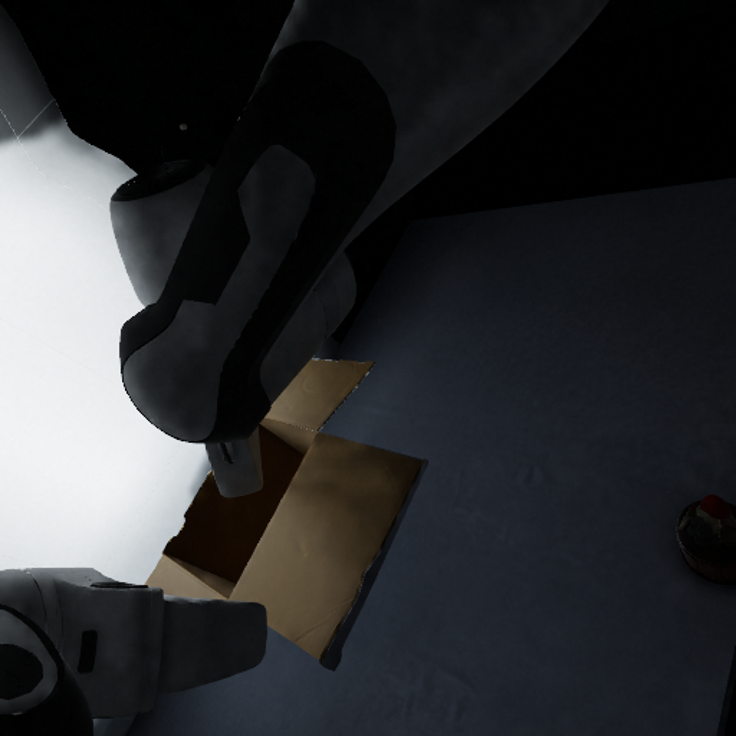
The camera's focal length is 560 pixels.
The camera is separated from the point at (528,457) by 612 mm.
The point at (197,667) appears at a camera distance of 323 mm.
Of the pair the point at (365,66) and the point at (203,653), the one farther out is the point at (203,653).
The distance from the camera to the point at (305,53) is 200 mm.
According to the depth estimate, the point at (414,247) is 959 mm from the camera.
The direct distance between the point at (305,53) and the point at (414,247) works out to 772 mm.
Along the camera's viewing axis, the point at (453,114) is 214 mm out.
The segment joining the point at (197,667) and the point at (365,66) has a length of 321 mm.
